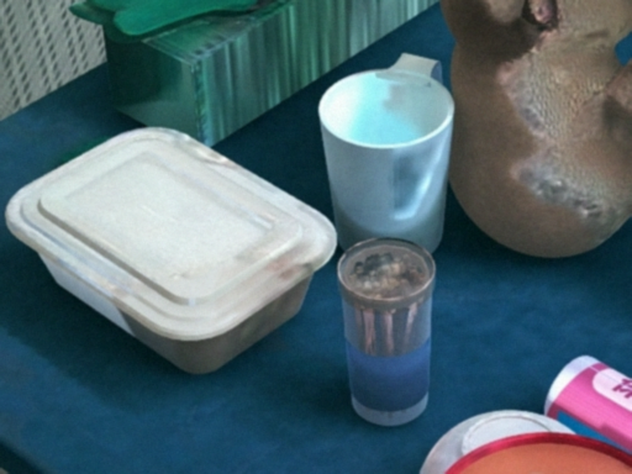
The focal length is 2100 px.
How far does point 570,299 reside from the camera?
49.09 inches

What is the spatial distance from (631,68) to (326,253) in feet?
0.67

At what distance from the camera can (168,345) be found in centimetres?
118.9

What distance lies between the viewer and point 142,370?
3.986 ft

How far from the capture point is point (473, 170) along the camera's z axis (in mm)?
1235

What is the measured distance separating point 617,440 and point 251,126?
1.302ft

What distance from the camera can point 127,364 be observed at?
122.0 centimetres

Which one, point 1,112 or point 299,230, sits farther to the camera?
point 1,112

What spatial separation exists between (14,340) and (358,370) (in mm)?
223

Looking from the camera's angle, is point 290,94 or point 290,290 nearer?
point 290,290

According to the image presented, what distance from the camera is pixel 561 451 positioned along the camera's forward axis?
0.99m

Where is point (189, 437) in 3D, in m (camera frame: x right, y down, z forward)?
(-0.070, 0.112, 1.170)

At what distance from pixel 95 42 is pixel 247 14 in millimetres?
655

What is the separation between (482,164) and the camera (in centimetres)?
122.8

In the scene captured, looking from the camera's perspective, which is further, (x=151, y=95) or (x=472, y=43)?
(x=151, y=95)

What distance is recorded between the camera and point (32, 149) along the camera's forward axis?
1.39m

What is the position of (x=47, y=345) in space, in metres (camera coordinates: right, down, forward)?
(-0.158, 0.064, 1.236)
